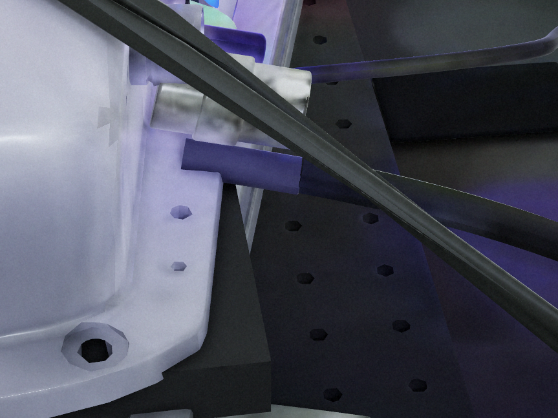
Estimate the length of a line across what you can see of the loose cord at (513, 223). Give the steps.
Actual size ≈ 1.1 cm
Opposite edges: (507, 244), (519, 208)
Size in the image = √((519 - 507)² + (244 - 208)²) = 38 px
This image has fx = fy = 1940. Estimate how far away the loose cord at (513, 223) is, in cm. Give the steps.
Distance from the camera = focal length × actual size / size in the image = 1940 × 1.1 / 38 = 56.2 cm
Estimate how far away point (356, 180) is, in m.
0.470
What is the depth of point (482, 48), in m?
0.730
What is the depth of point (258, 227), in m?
0.625
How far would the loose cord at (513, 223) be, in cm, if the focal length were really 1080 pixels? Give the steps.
Distance from the camera = focal length × actual size / size in the image = 1080 × 1.1 / 38 = 31.3 cm
